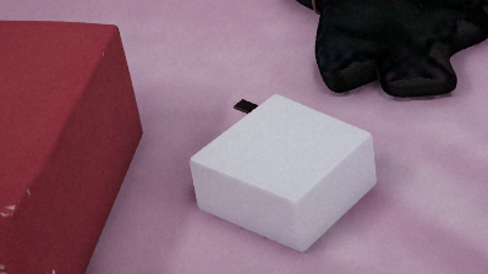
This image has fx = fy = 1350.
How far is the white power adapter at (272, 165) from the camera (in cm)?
51.9
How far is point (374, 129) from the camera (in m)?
0.559
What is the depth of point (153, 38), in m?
0.637
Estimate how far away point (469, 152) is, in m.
0.540
